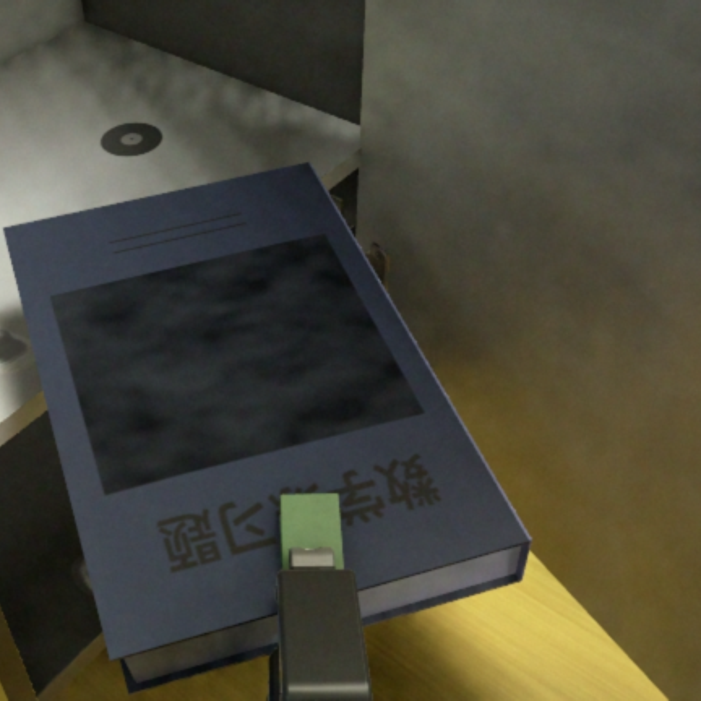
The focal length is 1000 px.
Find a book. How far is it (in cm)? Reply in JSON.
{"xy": [176, 401], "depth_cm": 43.5}
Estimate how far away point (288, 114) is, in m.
0.692
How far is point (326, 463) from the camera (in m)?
0.414
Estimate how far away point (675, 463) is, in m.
0.502
